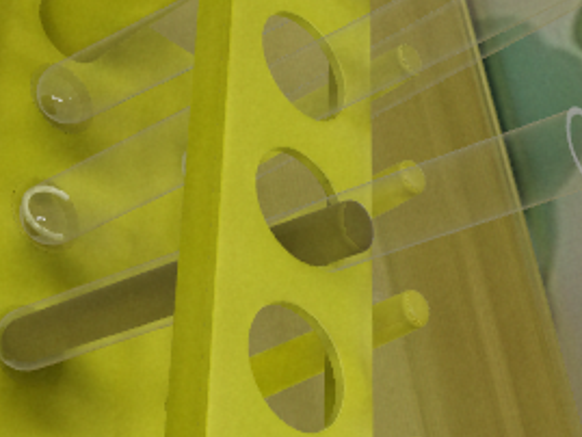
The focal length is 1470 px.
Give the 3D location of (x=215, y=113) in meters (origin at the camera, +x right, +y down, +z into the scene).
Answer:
(-0.013, -0.018, 0.261)

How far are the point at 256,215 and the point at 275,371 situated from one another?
0.221 ft

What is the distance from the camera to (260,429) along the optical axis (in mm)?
235

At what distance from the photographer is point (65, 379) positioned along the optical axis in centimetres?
31.5

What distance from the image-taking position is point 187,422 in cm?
23.0

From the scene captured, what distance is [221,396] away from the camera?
0.758 ft

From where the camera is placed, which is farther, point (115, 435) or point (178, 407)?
point (115, 435)

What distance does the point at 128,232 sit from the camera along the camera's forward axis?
34.5cm

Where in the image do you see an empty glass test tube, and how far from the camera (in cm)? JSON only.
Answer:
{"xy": [416, 42], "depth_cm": 26.4}

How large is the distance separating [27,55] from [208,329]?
129 millimetres

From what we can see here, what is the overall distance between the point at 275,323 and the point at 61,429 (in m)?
0.093

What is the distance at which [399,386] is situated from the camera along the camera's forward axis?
16.53 inches

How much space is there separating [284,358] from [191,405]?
8.1 centimetres

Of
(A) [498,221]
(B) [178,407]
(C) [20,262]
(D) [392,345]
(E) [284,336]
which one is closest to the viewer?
(B) [178,407]

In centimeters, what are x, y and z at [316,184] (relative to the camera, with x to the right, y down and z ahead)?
(0.8, -1.0, 42.7)

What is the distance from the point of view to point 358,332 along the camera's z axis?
0.862 ft

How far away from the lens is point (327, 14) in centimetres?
29.4

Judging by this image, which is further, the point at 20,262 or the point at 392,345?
the point at 392,345
